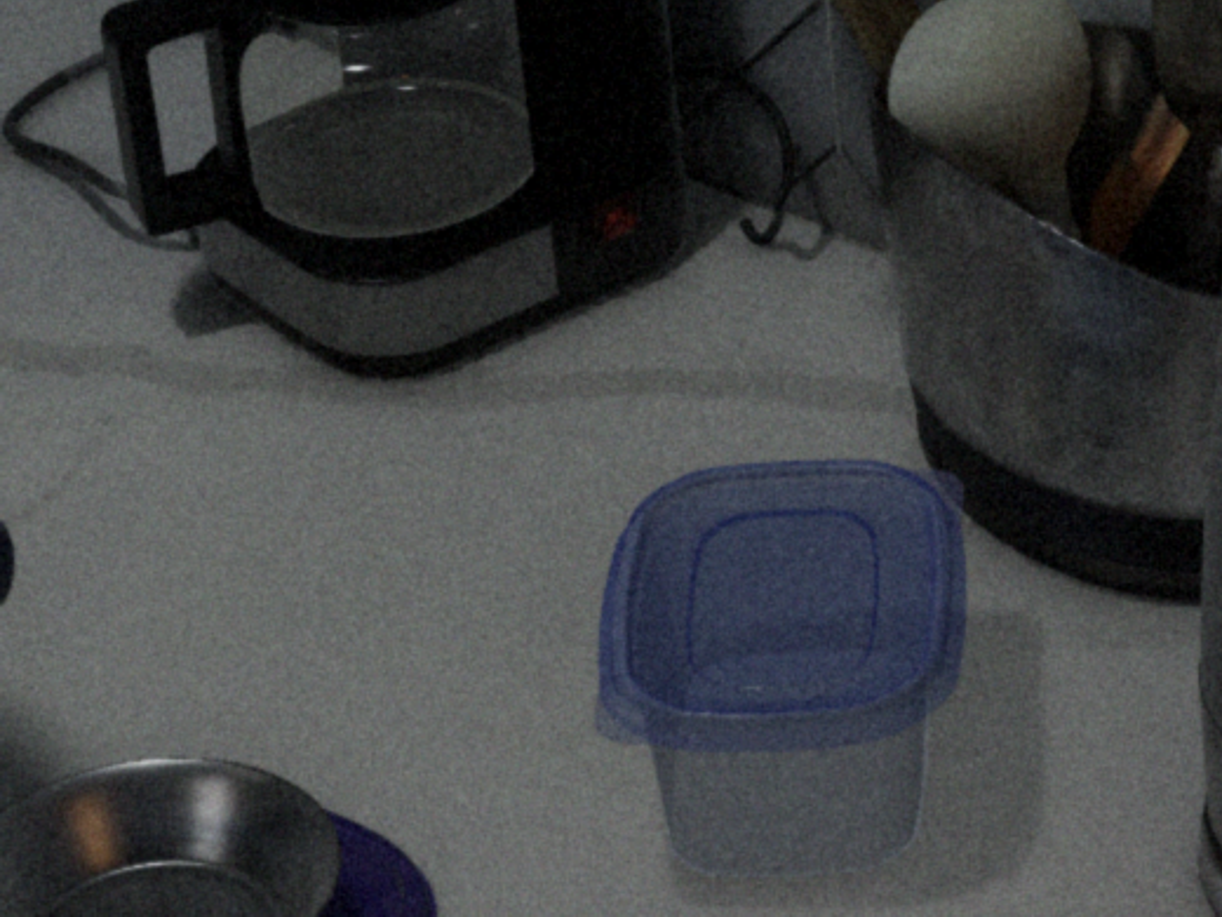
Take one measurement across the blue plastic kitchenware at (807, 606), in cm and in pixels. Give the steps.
Real size ≈ 12.2 cm
Endpoints: (601, 606), (965, 606)
Size in the image = 965 - 601 = 364 px
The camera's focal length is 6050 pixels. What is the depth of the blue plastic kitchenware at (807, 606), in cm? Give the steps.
Distance from the camera = focal length × real size / size in the image = 6050 × 12.2 / 364 = 202.8 cm
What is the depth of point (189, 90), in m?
2.489
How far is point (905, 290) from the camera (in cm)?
214.9
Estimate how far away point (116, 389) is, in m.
2.296
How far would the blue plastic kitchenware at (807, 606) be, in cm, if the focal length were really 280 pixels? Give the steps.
Distance from the camera = focal length × real size / size in the image = 280 × 12.2 / 364 = 9.4 cm
